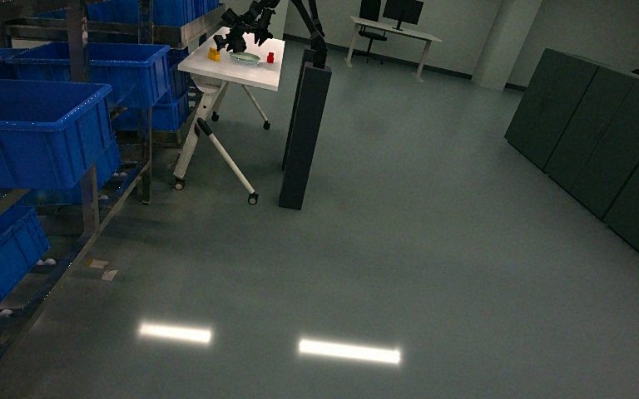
I want to know how far pixel [238, 35] is from the camera. [centimeters] Roughly is fine.
206
Range to pixel [103, 13] (centimeters)? Roughly is fine.
194
What distance is pixel [301, 71] from the camera at (centimeters)? Roughly is fine.
259
How far are pixel [103, 13] and pixel [168, 21] from each other (centimeters)? Roughly is fine.
30
Find which of pixel [113, 2] and pixel [81, 169] lies farther from the camera.
pixel [113, 2]
Find the distance between pixel [168, 21] and the camera. [centimeters] Roughly is fine.
197
Now find how far pixel [301, 71] is from pixel [162, 61]. [centimeters] Roughly is fine.
109
Give me the depth of pixel [162, 61]. [centimeters] Roughly is fine.
167
